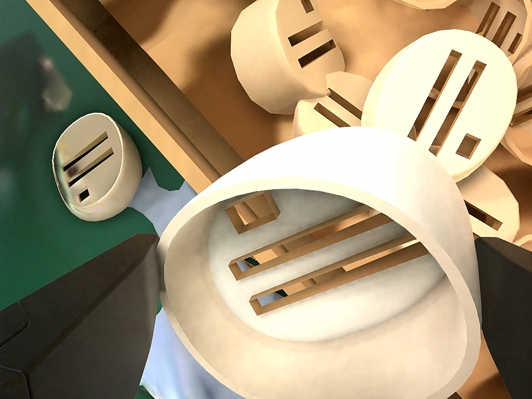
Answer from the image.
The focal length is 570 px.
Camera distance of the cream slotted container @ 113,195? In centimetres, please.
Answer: 33.7 centimetres
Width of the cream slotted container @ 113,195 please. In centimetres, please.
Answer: 5.4 centimetres
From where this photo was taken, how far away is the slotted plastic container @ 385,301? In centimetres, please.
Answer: 12.0 centimetres
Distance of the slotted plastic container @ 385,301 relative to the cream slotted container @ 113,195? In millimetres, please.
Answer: 248 millimetres
